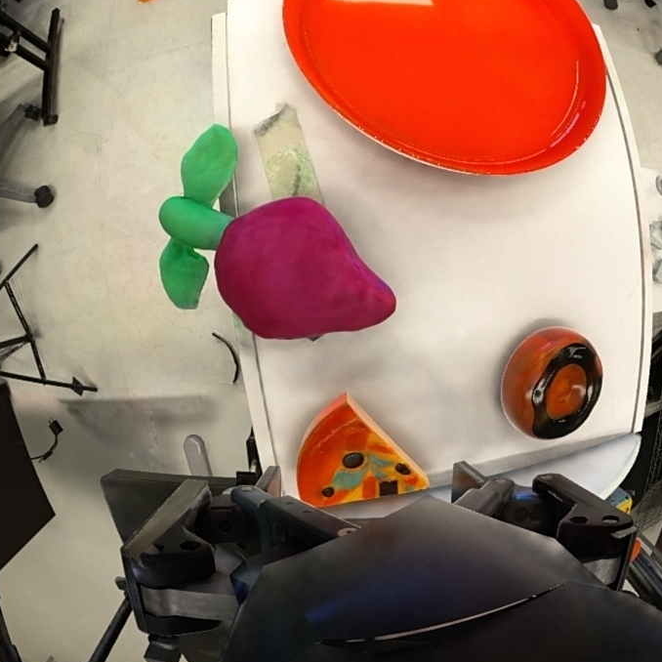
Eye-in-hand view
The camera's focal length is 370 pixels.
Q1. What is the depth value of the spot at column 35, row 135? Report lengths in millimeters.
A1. The distance from the camera to the spot at column 35, row 135 is 892 millimeters.

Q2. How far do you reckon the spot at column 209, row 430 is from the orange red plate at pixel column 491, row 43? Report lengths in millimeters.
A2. The orange red plate at pixel column 491, row 43 lies at a distance from the spot at column 209, row 430 of about 1131 millimeters.

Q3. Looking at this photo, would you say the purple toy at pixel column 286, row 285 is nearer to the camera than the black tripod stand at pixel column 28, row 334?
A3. Yes.

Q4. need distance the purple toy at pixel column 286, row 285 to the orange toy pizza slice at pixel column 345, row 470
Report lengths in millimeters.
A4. The orange toy pizza slice at pixel column 345, row 470 lies at a distance from the purple toy at pixel column 286, row 285 of about 99 millimeters.

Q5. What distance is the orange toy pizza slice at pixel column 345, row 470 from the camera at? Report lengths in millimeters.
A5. The orange toy pizza slice at pixel column 345, row 470 lies at roughly 173 millimeters from the camera.

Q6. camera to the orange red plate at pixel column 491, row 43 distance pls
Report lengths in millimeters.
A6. Relative to the camera, the orange red plate at pixel column 491, row 43 sits at a depth of 145 millimeters.

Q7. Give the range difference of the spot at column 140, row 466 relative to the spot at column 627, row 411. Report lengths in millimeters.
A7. The depth offset of the spot at column 140, row 466 relative to the spot at column 627, row 411 is 909 millimeters.

